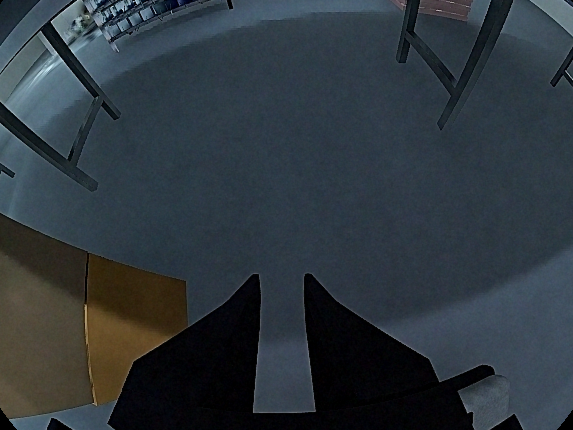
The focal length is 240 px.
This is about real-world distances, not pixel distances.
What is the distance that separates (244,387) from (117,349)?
424mm

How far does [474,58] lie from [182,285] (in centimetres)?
108.2

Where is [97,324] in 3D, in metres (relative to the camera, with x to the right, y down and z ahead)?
(-0.321, 0.190, 0.294)

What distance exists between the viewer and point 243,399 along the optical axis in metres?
0.074

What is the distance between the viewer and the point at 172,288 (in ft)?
1.878

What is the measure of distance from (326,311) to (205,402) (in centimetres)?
4.5

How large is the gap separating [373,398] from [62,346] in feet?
1.380

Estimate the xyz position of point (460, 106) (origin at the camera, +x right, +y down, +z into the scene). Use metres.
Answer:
(0.599, -0.366, 0.620)

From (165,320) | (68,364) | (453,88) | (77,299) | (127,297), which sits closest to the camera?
(68,364)

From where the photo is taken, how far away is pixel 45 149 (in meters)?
0.550

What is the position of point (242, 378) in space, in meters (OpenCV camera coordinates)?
(-0.017, 0.065, 0.080)

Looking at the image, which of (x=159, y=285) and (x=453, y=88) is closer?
(x=159, y=285)

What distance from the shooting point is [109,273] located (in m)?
0.357

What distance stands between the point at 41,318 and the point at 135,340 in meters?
0.222

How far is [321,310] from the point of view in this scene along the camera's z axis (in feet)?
0.233

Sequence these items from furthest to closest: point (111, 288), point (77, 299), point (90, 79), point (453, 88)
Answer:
1. point (90, 79)
2. point (453, 88)
3. point (111, 288)
4. point (77, 299)

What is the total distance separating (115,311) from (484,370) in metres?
0.848

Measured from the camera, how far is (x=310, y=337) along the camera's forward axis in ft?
0.303

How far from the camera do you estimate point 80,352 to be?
23.9 centimetres

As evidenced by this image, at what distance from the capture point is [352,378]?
1.52 inches

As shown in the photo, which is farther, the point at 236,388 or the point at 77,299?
the point at 77,299

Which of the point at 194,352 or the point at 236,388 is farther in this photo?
the point at 236,388

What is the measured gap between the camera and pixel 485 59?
0.423 meters
